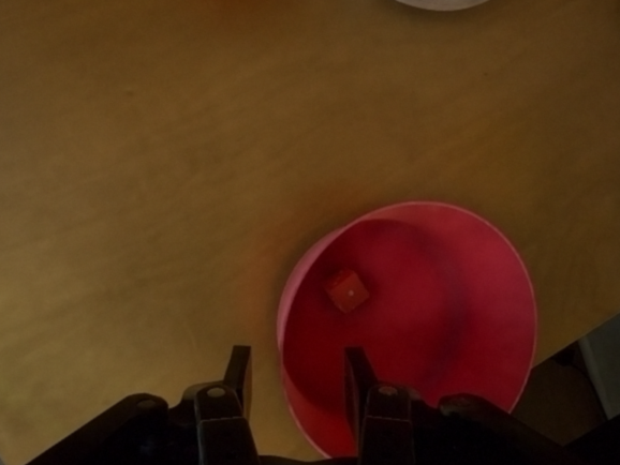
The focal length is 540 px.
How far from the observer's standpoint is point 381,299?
27.1cm

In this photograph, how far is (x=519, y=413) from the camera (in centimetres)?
128.7

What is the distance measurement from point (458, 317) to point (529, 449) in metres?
0.159

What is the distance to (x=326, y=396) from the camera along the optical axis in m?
0.268

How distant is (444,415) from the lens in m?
0.146

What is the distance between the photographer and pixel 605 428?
48.9cm

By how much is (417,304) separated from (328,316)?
1.90 inches

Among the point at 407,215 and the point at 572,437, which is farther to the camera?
the point at 572,437

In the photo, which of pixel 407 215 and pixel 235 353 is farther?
pixel 407 215

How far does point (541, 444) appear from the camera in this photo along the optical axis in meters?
0.130

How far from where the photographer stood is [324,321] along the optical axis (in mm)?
263

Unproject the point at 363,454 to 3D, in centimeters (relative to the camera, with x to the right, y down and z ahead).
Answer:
(1.1, 4.7, 11.6)

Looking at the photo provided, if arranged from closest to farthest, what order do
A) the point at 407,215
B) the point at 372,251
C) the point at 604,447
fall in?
the point at 407,215 < the point at 372,251 < the point at 604,447

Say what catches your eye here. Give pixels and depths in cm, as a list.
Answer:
- red die (345,296): 24.8 cm

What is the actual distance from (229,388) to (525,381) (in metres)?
0.151

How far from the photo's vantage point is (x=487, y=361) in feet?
0.867

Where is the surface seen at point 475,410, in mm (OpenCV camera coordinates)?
(43, 47, 145)
